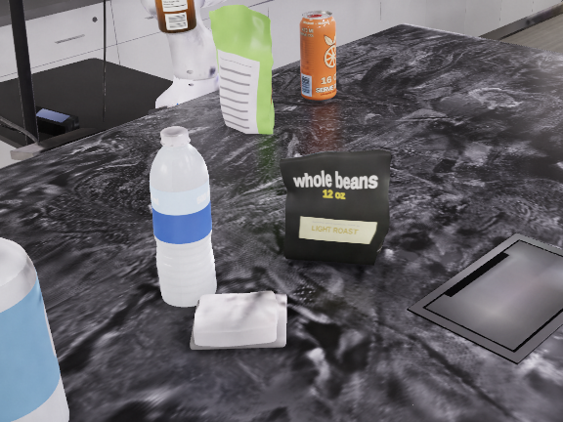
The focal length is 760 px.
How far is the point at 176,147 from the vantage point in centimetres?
77.6

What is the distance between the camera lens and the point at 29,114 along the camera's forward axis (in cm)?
180.7

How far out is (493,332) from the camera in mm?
796

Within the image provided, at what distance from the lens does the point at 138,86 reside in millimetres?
2266

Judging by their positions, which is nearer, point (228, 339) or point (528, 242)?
point (228, 339)

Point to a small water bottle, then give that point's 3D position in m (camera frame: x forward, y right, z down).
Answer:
[189, 267], at (0.829, -0.102, 0.062)

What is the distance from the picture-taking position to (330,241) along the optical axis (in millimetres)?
909

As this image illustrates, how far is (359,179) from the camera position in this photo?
34.44 inches

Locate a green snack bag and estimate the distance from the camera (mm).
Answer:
[246, 76], 1242 mm

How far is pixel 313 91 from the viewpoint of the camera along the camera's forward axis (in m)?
1.399

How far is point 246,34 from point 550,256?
59.3 cm

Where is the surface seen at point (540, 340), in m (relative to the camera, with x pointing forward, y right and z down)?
(0.782, 0.264, 0.133)

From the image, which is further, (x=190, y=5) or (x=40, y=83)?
(x=40, y=83)

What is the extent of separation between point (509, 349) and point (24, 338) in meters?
0.470

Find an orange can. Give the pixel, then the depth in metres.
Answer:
[319,67], 1.375 metres

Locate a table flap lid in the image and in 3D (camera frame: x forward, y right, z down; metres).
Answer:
(523,278), at (0.880, 0.279, 0.078)

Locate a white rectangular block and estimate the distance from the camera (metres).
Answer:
(223, 329), 0.775 metres

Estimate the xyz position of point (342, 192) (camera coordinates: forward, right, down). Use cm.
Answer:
(88.2, 7.1, -2.1)

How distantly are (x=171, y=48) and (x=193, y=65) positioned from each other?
0.062 m

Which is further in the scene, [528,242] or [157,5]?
[157,5]

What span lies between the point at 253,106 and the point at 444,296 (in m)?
0.543

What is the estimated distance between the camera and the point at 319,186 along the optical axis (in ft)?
2.909
